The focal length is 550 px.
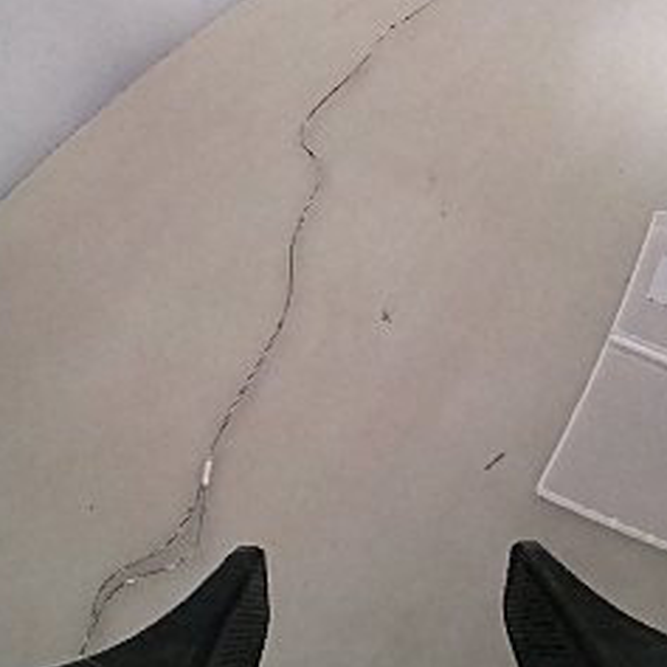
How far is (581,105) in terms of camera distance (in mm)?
358

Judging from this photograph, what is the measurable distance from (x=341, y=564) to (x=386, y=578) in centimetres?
2.4

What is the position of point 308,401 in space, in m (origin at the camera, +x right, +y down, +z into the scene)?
(-0.014, 0.039, 0.311)

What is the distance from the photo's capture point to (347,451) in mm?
293

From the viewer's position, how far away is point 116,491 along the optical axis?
310 mm

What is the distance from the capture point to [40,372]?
360mm

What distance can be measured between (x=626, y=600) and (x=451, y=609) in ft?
0.280

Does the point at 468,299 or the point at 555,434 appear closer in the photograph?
the point at 555,434

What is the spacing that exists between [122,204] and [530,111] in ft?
1.094

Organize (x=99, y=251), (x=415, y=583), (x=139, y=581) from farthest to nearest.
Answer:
(x=99, y=251) → (x=139, y=581) → (x=415, y=583)

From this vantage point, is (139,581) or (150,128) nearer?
(139,581)

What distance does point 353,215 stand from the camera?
360mm

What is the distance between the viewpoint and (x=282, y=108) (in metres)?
0.425

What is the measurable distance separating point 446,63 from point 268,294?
24.8 cm

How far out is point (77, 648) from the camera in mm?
270

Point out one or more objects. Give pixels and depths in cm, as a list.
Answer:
- translucent case (665, 482): 24.1 cm

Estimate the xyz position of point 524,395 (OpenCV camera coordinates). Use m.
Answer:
(0.102, 0.036, 0.283)

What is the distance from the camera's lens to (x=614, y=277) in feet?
0.975
